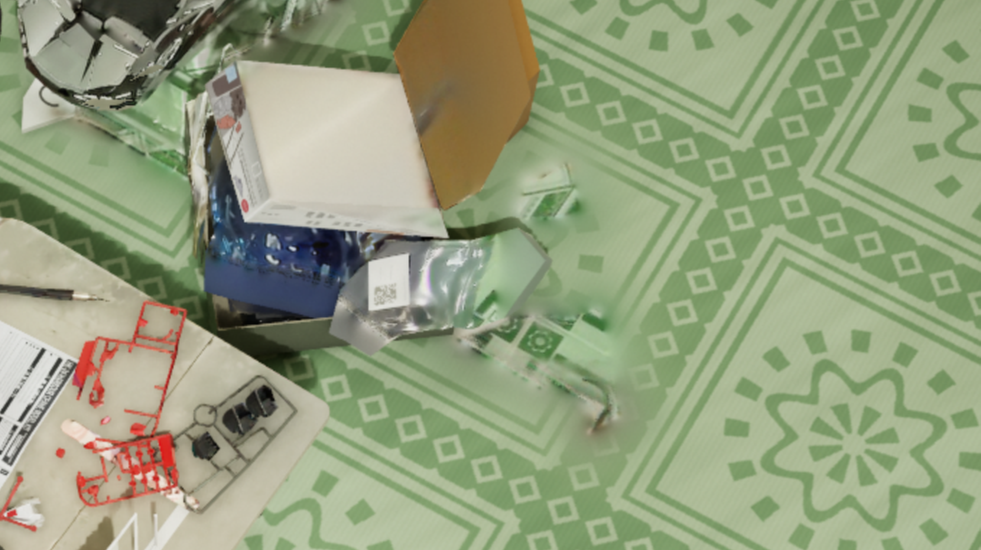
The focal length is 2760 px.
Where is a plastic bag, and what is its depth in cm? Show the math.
Pixel: (389, 279)
Opposite edges: (335, 309), (546, 253)
Size in the image = √((546 - 335)² + (309 - 253)²) = 218 px
Actual size ≈ 21.1 cm
Depth = focal length × actual size / size in the image = 2760 × 21.1 / 218 = 267.1 cm
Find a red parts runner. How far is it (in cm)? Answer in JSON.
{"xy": [87, 365], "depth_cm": 243.5}
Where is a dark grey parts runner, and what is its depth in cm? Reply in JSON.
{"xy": [243, 415], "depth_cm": 241.2}
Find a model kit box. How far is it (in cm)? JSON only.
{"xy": [333, 158], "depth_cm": 260.4}
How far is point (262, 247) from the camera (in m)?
2.635
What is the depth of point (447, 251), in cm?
266.2
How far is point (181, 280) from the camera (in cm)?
273.7
